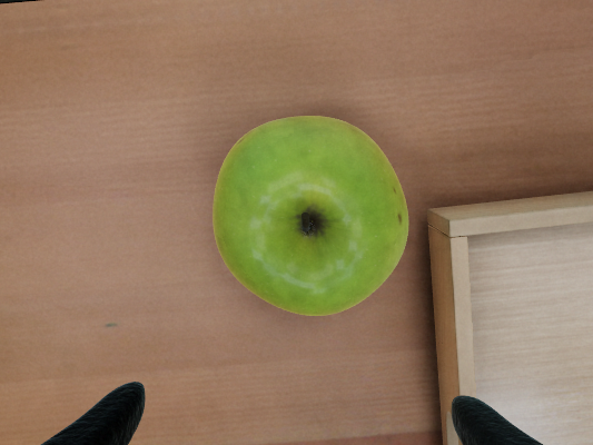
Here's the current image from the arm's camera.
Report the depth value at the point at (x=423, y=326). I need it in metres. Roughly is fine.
Its depth is about 0.25 metres.
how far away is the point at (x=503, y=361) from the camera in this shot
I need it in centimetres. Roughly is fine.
24 centimetres or so.
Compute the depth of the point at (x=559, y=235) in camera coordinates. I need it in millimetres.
Estimated at 234 millimetres.
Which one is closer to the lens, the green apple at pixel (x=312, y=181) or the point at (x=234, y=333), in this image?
The green apple at pixel (x=312, y=181) is nearer the lens.
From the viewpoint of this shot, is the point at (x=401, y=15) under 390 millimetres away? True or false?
true
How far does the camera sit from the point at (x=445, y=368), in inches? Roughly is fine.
About 9 inches from the camera.
